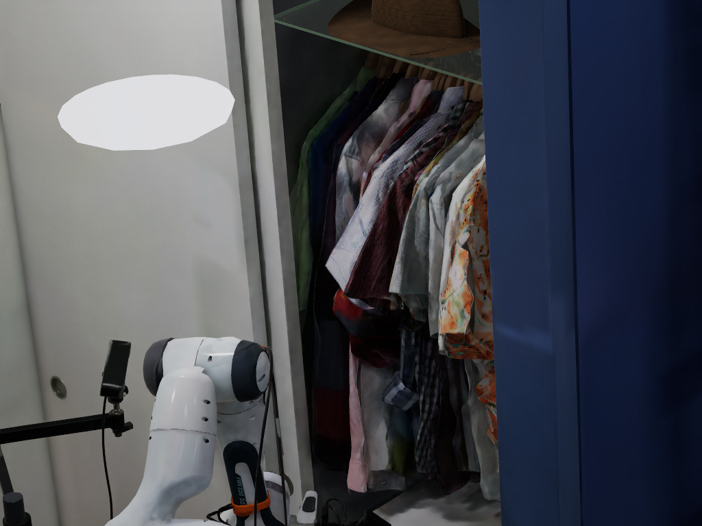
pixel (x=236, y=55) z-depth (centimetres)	418
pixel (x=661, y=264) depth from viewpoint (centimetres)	384
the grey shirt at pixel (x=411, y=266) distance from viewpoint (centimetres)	420
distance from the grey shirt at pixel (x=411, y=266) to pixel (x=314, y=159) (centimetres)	32
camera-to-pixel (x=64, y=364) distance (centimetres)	495
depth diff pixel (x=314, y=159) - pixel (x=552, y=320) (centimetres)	69
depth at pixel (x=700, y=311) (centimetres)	396
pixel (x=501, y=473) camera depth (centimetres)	391
